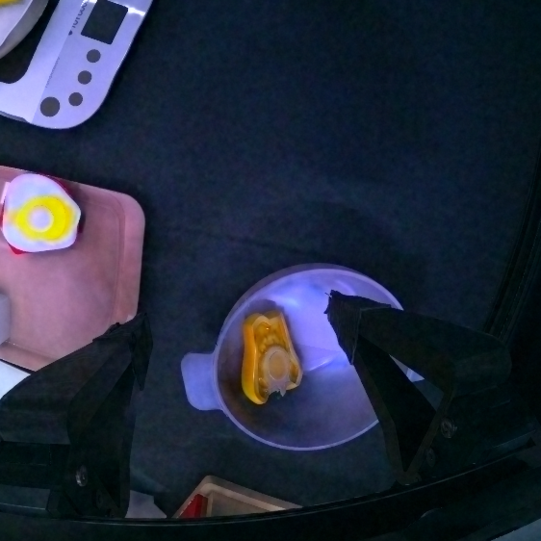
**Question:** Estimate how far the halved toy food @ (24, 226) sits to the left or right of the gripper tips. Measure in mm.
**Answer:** 127 mm to the left

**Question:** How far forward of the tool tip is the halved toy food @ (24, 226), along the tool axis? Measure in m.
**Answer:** 0.085 m

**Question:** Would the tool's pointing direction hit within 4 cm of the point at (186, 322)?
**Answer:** No

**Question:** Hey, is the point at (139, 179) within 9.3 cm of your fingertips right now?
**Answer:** No

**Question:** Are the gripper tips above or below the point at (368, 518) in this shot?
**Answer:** Above

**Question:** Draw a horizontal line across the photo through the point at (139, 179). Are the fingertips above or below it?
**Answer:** Below

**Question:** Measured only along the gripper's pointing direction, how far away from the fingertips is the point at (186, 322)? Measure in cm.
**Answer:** 8.6 cm

